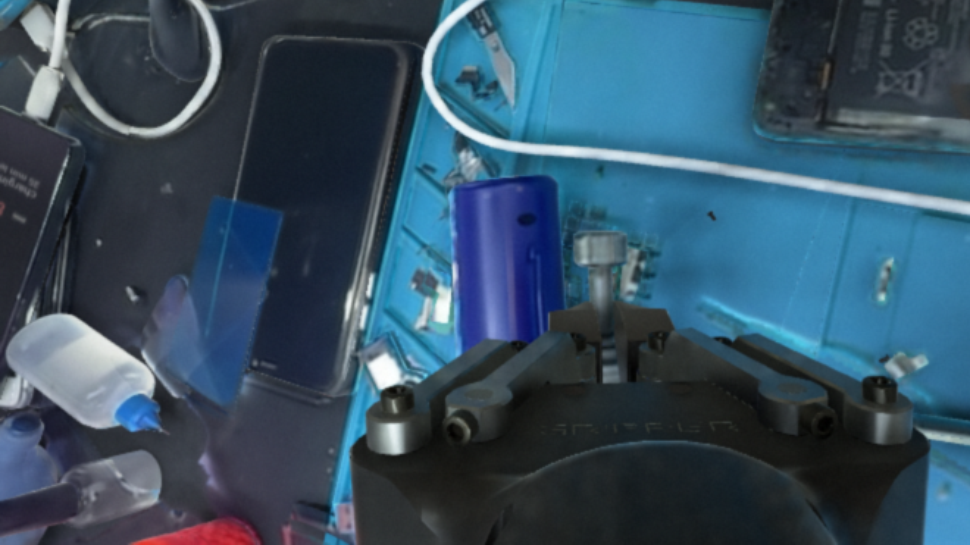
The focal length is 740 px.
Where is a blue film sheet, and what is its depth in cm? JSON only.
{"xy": [241, 256], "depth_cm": 32.8}
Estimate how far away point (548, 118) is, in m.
0.292
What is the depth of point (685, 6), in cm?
27.3
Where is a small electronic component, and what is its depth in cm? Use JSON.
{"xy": [443, 306], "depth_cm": 29.7}
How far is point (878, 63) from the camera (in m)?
0.240
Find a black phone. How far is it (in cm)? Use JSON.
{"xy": [312, 105], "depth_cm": 32.4}
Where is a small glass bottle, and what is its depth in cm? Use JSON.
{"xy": [103, 482], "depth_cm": 32.8}
